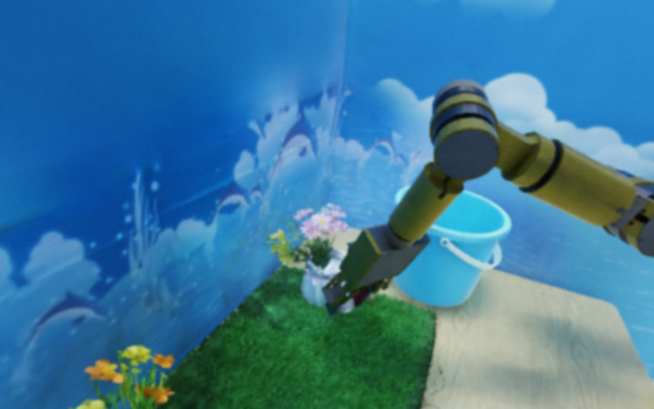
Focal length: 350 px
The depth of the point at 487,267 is 23.2 inches.
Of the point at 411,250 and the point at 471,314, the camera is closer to the point at 411,250.
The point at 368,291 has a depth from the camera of 22.2 inches.
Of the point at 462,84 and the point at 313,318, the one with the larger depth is the point at 313,318.
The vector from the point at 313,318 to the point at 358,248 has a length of 8.5 inches.
